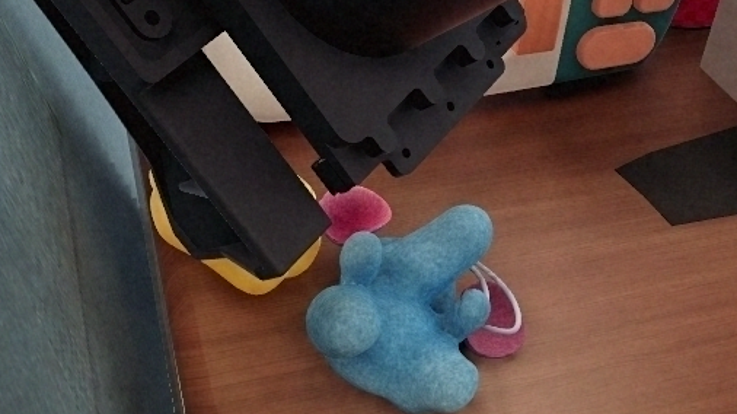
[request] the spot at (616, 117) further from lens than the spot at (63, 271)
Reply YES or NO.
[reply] YES.
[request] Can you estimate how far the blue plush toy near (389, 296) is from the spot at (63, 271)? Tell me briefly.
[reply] Approximately 0.116 m.
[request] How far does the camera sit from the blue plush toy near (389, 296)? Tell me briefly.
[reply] The depth is 0.267 m.
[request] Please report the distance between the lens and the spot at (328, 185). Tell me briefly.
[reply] Roughly 0.207 m.
